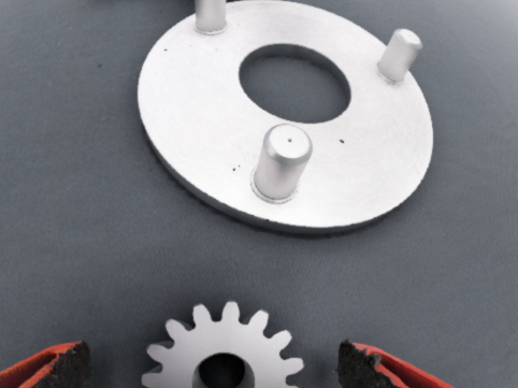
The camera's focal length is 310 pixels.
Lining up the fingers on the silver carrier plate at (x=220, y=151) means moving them 0.2 cm right and 6.4 cm up.
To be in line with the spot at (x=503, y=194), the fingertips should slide 15.3 cm right.
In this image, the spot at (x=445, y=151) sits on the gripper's right.
